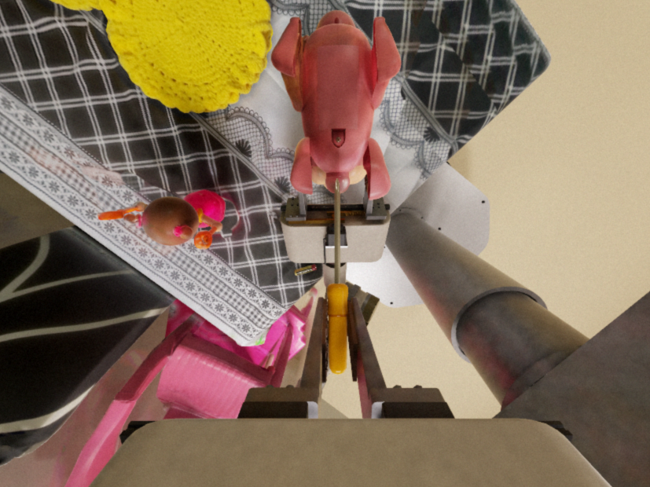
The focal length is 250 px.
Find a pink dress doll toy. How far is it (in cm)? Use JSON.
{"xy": [182, 217], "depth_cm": 37.4}
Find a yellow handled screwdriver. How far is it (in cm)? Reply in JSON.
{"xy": [337, 327], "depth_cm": 16.7}
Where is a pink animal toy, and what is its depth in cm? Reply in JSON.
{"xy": [360, 154], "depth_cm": 20.8}
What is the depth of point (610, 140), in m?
1.19
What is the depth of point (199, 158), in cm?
48.8
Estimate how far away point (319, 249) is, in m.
0.36
